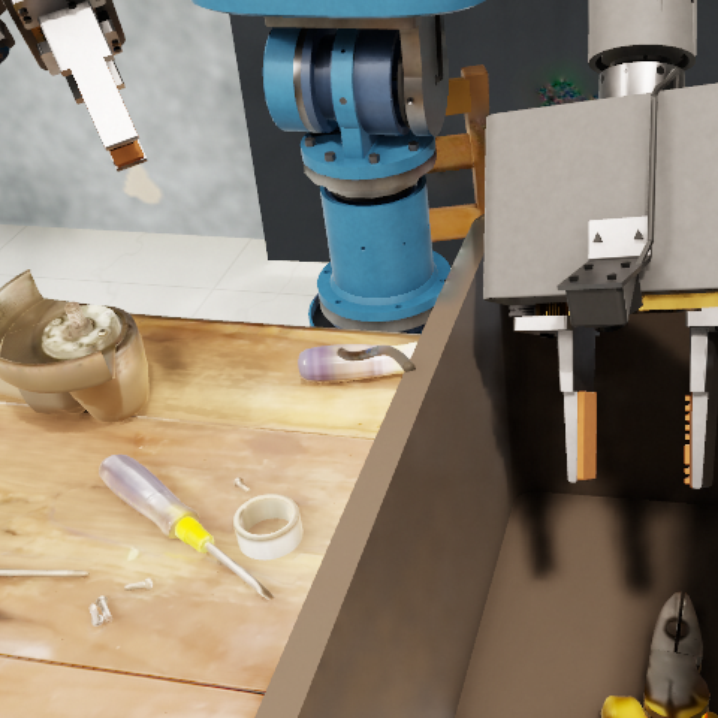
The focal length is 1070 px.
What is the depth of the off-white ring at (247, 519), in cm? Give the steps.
Physical size ≈ 3.8 cm
Edge pixels: (236, 533), (300, 520)
Size in pixels = sqrt((300 - 236)^2 + (533 - 520)^2) = 65 px
Distance = focal length * physical size / size in pixels = 1070 * 3.8 / 65 = 62.6 cm
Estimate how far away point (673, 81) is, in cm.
45.2
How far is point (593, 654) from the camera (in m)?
0.568
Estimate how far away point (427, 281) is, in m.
1.050
